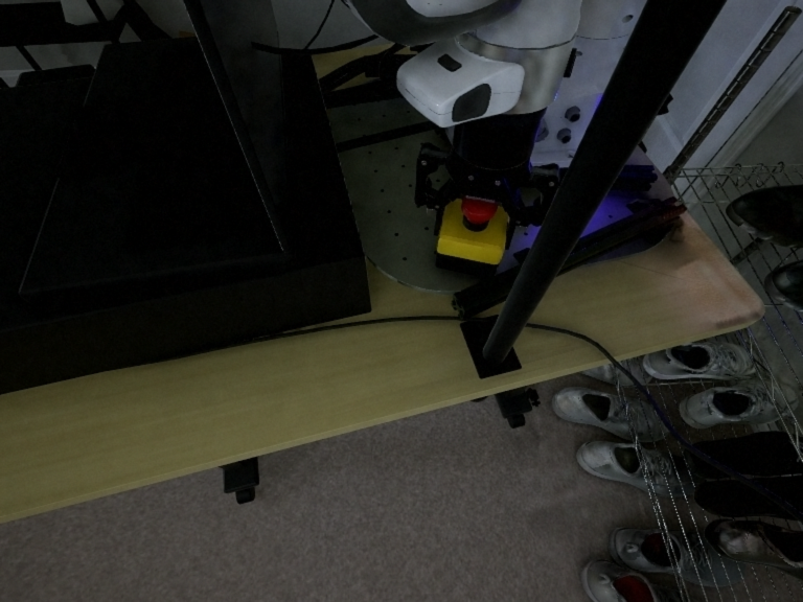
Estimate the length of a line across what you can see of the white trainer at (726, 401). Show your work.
Actual size: about 8.7 cm
Edge pixels: (724, 386), (731, 423)
Size in pixels = sqrt((731 - 724)^2 + (423 - 386)^2) = 38 px
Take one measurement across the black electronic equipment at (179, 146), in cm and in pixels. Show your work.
Actual size: about 24.1 cm
Edge pixels: (62, 155), (287, 139)
Size in pixels = sqrt((287 - 62)^2 + (155 - 139)^2) = 226 px
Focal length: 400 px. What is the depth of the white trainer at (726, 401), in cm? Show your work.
Depth = focal length * actual size / size in pixels = 400 * 8.7 / 38 = 91.6 cm
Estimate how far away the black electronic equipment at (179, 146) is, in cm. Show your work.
Depth = focal length * actual size / size in pixels = 400 * 24.1 / 226 = 42.7 cm
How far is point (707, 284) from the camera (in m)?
0.49
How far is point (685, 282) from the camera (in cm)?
49.0
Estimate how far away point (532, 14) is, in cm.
25.8
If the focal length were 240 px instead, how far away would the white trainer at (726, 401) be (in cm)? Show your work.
Depth = focal length * actual size / size in pixels = 240 * 8.7 / 38 = 54.9 cm
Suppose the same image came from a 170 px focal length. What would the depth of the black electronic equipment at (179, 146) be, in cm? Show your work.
Depth = focal length * actual size / size in pixels = 170 * 24.1 / 226 = 18.1 cm
